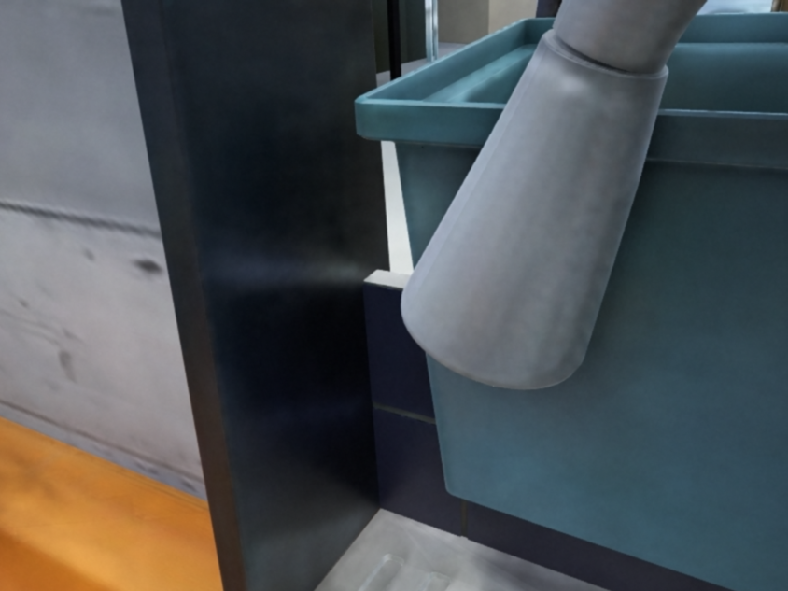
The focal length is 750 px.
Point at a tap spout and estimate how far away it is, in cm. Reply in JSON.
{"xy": [583, 124], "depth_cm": 11.1}
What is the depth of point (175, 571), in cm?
27.3
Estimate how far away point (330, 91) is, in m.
0.205
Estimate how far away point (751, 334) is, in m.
0.142
